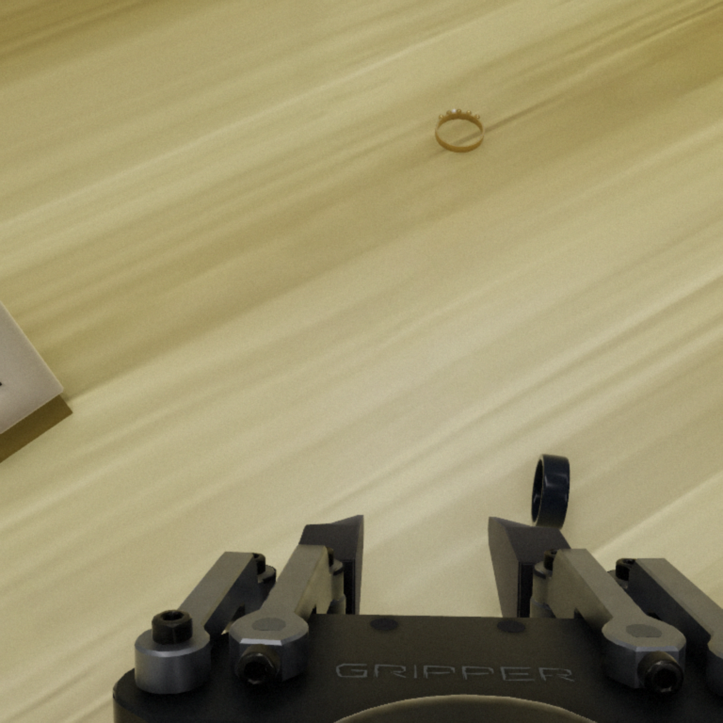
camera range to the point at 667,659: 11.2 cm
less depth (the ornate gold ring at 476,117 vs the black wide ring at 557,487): the black wide ring
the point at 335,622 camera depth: 13.8 cm
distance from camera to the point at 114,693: 11.6 cm
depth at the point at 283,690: 11.6 cm
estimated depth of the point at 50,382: 28.4 cm
